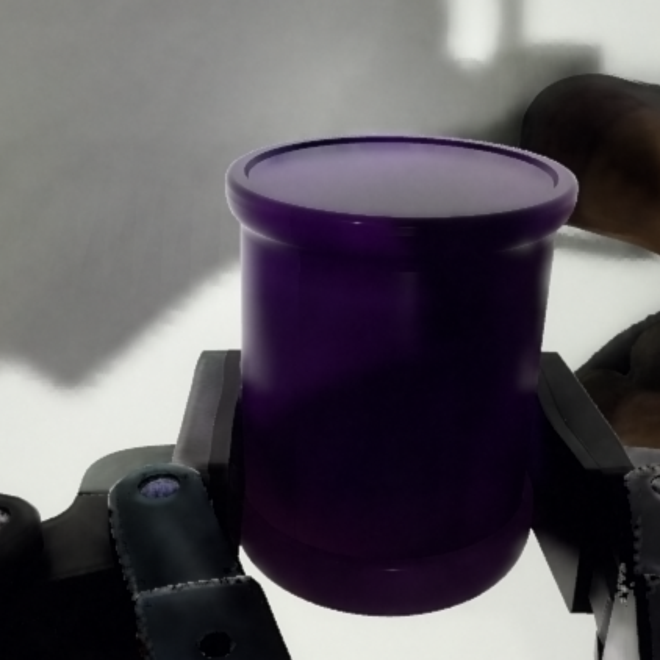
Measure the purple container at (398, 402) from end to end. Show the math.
Actual size ~ 6.2 cm
Opposite edges: (401, 134), (401, 559)
Size in the image = 559 - 134 = 425 px
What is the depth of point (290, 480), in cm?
11.8
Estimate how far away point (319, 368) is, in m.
0.109
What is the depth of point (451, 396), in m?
0.109
